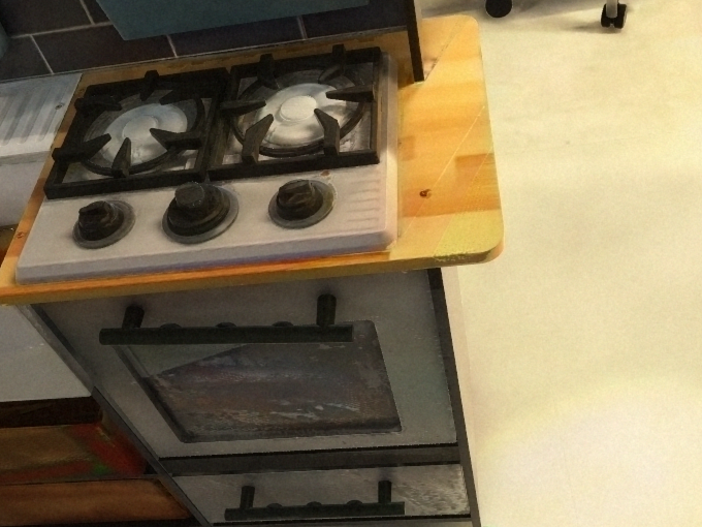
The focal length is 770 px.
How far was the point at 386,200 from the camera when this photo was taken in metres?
0.562

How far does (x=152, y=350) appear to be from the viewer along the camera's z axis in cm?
70.1

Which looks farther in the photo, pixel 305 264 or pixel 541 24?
pixel 541 24

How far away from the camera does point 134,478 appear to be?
0.914 m

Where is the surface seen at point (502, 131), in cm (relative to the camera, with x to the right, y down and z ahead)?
(28.6, -24.9, 144.9)

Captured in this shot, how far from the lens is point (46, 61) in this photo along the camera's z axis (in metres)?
0.764

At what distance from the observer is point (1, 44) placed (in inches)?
28.55

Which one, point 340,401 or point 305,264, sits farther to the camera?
point 340,401

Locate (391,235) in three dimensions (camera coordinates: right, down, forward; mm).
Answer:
(29, -20, 549)

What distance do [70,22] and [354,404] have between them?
0.458 m

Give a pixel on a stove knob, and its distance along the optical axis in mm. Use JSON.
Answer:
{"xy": [294, 197], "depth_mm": 557}

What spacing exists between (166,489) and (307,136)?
1.726 feet

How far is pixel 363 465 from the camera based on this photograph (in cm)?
84.5

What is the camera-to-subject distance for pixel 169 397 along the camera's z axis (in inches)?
30.05

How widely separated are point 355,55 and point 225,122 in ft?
0.425

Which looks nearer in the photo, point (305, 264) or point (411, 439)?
point (305, 264)

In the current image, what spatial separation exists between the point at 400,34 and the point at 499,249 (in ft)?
0.907

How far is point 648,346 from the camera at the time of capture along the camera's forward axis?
1.105 meters
